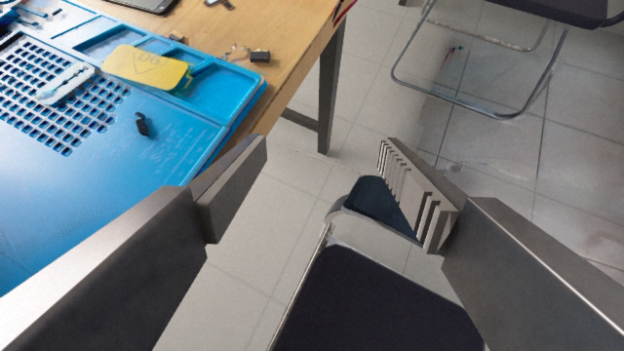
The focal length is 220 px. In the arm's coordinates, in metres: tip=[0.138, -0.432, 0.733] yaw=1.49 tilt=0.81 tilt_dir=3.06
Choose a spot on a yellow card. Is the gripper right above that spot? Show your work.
Yellow card: pixel (145, 62)
Where the gripper would land: (315, 248)
Offset right in the image ≈ -0.136 m
Offset up in the image ≈ 0.090 m
Image right, in the arm's axes = (cos(yaw), sin(yaw)) = (cos(1.49), sin(1.49)) = (0.081, 0.997)
Image up, in the arm's axes = (-sin(yaw), cos(yaw)) = (-0.997, 0.081)
Move = offset right · image right + offset up · image up = -0.136 · (0.081, 0.997) + 0.090 · (-0.997, 0.081) = (-0.101, -0.128) m
Goal = tip + move = (0.138, -0.432) + (-0.101, -0.128) = (0.037, -0.560) m
Length of the move = √((-0.101)² + (-0.128)²) = 0.163 m
Lined up (within 0.02 m)? 0.163 ≥ 0.02, so no
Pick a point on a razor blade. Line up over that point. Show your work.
Razor blade: pixel (48, 93)
Where the gripper would land: (315, 248)
Offset right in the image ≈ -0.203 m
Offset up in the image ≈ 0.062 m
Image right, in the arm's axes = (cos(yaw), sin(yaw)) = (cos(1.49), sin(1.49)) = (0.081, 0.997)
Image up, in the arm's axes = (-sin(yaw), cos(yaw)) = (-0.997, 0.081)
Move = offset right · image right + offset up · image up = -0.203 · (0.081, 0.997) + 0.062 · (-0.997, 0.081) = (-0.078, -0.197) m
Goal = tip + move = (0.138, -0.432) + (-0.078, -0.197) = (0.060, -0.629) m
Length of the move = √((-0.078)² + (-0.197)²) = 0.212 m
Lined up to begin with (within 0.02 m)? 0.212 ≥ 0.02, so no
